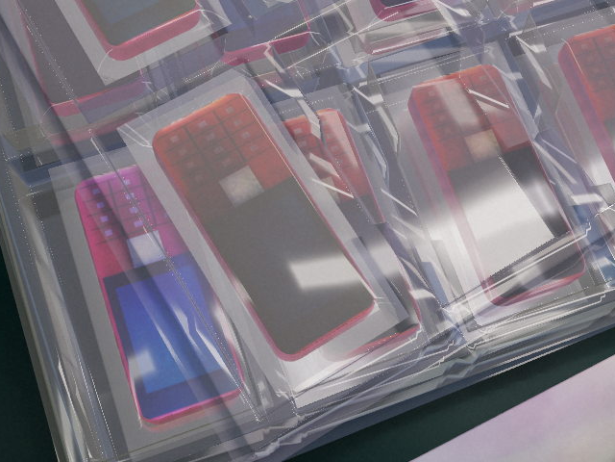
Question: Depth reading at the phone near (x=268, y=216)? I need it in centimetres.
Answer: 35.9

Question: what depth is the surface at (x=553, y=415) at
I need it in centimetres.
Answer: 41.2

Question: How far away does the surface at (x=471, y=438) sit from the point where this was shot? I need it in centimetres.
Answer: 40.7

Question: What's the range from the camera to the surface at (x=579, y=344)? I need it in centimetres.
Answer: 42.6

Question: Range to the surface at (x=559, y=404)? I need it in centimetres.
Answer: 41.4

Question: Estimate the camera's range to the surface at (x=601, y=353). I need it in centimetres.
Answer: 42.5

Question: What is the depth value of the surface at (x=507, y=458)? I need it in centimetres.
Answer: 40.5

